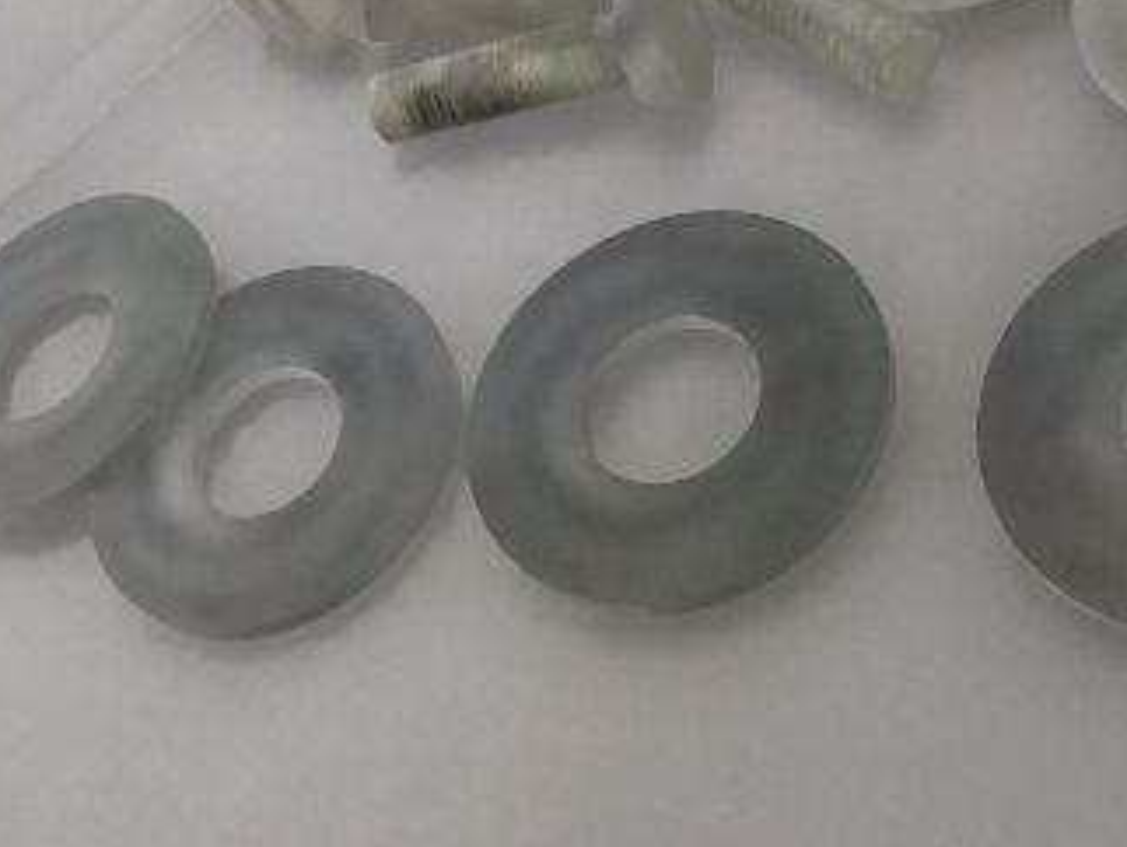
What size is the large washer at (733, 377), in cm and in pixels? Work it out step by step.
Physical size ≈ 2.9 cm
Opposite edges: (493, 538), (867, 289)
Apparent size = √((867 - 493)² + (538 - 289)²) = 449 px
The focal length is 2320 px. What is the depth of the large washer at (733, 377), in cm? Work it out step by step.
Depth = focal length × physical size / apparent size = 2320 × 2.9 / 449 = 15.0 cm
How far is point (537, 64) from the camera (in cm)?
16.8
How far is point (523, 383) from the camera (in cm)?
15.6
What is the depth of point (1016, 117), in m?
0.157
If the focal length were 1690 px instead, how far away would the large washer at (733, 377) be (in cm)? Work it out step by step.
Depth = focal length × physical size / apparent size = 1690 × 2.9 / 449 = 10.9 cm
